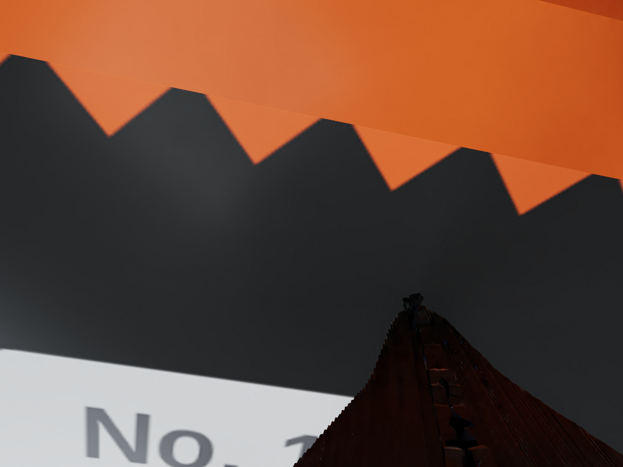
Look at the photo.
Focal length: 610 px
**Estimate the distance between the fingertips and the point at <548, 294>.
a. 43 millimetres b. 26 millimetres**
b. 26 millimetres

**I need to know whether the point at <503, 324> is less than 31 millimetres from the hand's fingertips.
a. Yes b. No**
a. Yes

